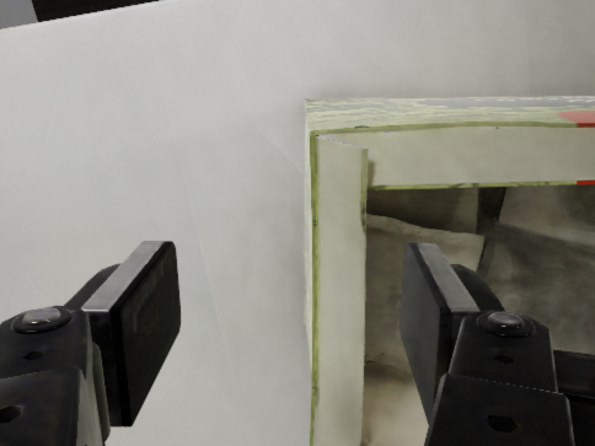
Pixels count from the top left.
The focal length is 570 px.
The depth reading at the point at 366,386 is 27.2 cm.
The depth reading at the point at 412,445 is 23.1 cm.
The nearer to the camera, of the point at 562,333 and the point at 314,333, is the point at 314,333.
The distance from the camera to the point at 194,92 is 30.2 cm.
